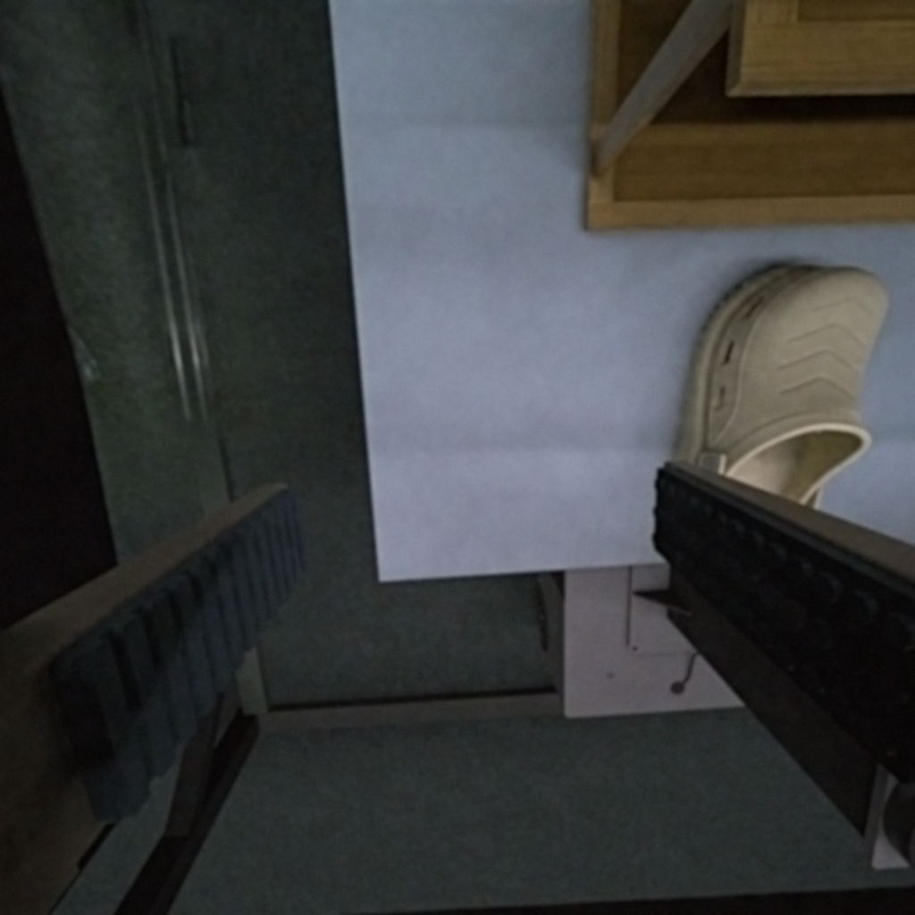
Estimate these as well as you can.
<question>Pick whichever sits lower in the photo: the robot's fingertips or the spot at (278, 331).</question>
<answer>The robot's fingertips.</answer>
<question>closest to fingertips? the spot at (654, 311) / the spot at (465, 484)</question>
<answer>The spot at (465, 484).</answer>
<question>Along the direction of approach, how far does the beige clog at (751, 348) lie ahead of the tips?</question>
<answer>23.5 centimetres.</answer>
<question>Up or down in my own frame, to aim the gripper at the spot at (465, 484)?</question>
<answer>Down.</answer>
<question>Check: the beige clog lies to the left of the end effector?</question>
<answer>No.</answer>
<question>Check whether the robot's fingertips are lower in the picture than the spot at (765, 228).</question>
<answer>Yes.</answer>
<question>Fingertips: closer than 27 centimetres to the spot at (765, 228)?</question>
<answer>No.</answer>
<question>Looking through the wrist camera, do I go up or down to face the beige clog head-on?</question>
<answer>Up.</answer>
